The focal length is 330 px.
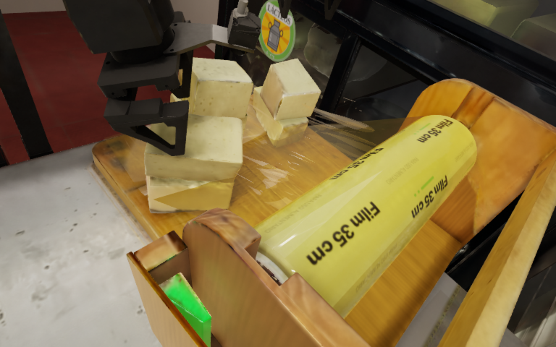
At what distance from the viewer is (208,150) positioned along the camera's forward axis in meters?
0.37

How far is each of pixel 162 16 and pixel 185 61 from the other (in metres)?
0.05

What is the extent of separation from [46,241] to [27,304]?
0.260 feet

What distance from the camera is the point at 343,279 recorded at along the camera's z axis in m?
0.23

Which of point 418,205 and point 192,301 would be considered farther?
point 418,205

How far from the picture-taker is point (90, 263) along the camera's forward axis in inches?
15.68

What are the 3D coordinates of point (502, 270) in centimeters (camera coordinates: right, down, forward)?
(15.0, 6.4, 21.8)

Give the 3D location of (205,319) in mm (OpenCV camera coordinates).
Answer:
(-50, 101, 225)

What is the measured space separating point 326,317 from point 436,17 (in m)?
0.72

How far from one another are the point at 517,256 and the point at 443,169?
0.15m

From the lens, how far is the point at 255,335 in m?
0.22

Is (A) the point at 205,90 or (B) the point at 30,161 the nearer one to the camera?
(A) the point at 205,90

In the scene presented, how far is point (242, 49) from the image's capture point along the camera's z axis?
0.29 m

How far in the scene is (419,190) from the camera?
0.32 metres

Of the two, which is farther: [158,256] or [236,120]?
[236,120]

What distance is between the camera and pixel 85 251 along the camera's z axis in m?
0.41

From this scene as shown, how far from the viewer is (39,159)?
49.1cm
